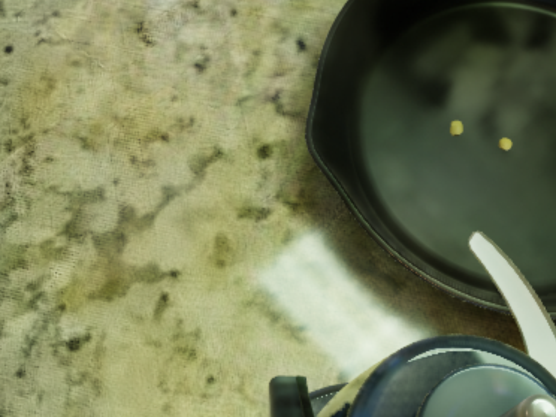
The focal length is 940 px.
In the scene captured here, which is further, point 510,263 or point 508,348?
point 510,263

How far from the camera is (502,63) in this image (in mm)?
381

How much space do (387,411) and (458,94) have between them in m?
0.26

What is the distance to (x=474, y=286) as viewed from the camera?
0.34m

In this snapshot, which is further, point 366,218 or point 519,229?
point 519,229

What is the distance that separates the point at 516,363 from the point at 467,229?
8.85 inches

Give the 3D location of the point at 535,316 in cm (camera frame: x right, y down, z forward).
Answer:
(6.8, 2.8, 24.9)

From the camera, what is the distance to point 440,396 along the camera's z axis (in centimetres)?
11.9

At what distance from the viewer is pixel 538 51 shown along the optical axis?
38.4cm

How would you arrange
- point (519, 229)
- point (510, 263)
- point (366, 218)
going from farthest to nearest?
point (519, 229), point (366, 218), point (510, 263)

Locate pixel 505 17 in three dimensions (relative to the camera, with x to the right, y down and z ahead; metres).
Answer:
(0.095, -0.080, 0.389)

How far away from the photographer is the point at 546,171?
0.36 meters

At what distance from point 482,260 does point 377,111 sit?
5.15 inches

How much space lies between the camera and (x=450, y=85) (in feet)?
1.24

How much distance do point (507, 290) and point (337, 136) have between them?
12.0 cm

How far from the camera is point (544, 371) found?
0.13 m

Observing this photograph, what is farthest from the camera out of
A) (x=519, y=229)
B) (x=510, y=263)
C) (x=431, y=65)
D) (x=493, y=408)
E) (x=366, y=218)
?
(x=431, y=65)

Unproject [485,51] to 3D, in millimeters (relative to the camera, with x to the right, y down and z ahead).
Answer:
(85, -64, 383)

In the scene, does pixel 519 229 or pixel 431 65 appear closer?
pixel 519 229

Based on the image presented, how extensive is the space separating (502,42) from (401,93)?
0.05 metres

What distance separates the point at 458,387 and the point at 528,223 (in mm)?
248

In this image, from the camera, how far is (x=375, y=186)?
0.36 metres

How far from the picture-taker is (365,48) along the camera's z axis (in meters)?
0.37
